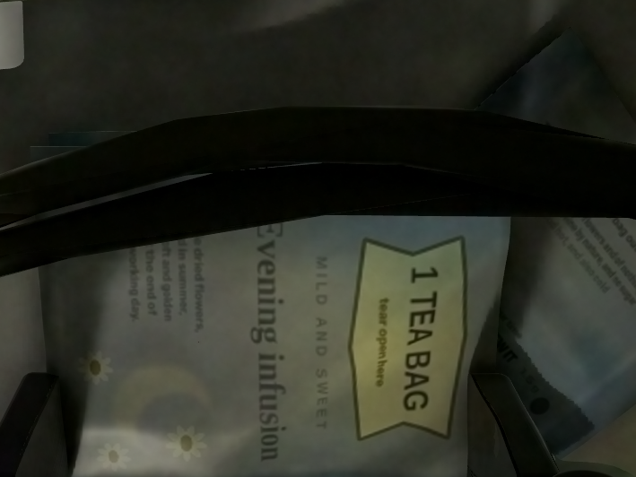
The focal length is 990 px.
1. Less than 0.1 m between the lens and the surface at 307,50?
No
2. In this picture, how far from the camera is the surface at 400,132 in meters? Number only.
0.075
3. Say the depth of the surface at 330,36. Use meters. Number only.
0.172
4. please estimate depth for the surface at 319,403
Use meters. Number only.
0.171
